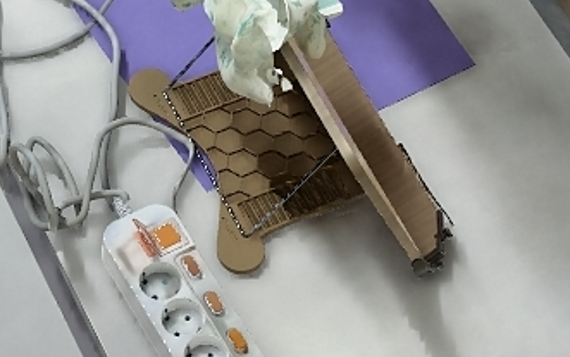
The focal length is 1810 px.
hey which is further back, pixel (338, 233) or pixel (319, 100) pixel (338, 233)
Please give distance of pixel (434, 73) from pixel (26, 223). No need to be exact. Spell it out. forty-four centimetres
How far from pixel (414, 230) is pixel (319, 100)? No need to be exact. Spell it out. twenty-five centimetres
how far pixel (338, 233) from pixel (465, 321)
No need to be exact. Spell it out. fifteen centimetres
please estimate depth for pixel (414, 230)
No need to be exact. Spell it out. one hundred seventy-one centimetres
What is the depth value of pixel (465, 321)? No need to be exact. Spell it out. one hundred sixty-nine centimetres
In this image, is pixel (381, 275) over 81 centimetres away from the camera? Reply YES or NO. YES
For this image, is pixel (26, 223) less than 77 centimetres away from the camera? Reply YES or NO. NO
